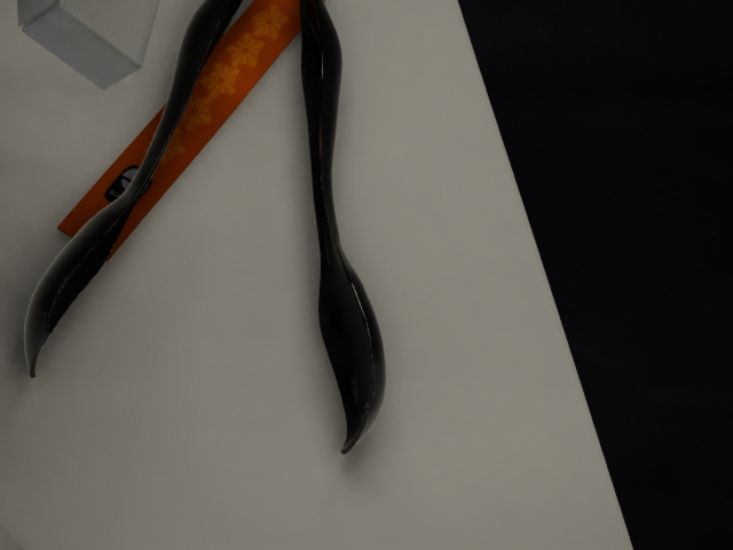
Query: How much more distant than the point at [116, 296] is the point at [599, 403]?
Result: 95 centimeters
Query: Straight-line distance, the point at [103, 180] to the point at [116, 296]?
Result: 6 centimeters
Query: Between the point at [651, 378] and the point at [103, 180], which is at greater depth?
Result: the point at [651, 378]
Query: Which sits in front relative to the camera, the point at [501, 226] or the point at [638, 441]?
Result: the point at [501, 226]
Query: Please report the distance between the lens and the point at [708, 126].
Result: 199 centimeters
